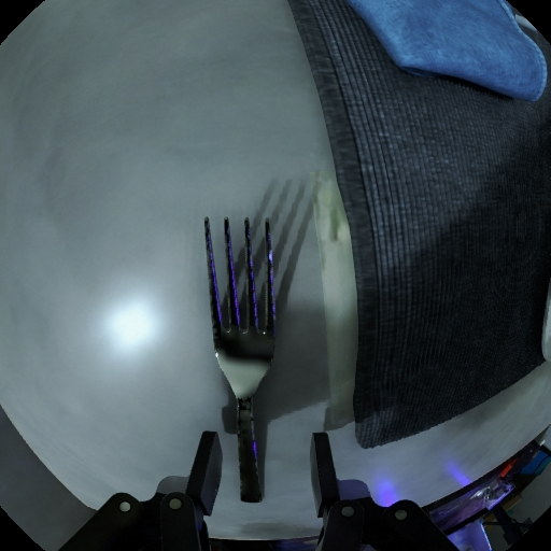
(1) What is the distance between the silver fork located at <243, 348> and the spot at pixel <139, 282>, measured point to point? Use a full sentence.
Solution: Measured point to point, the silver fork located at <243, 348> and the spot at pixel <139, 282> are 5.0 cm apart.
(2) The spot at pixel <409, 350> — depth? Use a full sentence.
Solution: Measured from the camera, the spot at pixel <409, 350> is 9.9 cm away.
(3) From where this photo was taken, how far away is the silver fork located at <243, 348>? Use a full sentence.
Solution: From where the picture was taken, the silver fork located at <243, 348> is about 9.5 cm away.
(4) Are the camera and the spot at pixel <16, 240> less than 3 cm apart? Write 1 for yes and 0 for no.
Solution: 0
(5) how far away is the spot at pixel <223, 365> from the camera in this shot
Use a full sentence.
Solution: The spot at pixel <223, 365> sits 9.5 cm from the camera.
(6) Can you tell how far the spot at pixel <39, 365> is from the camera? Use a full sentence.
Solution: From the viewpoint of this photo, the spot at pixel <39, 365> is 10.0 cm away.
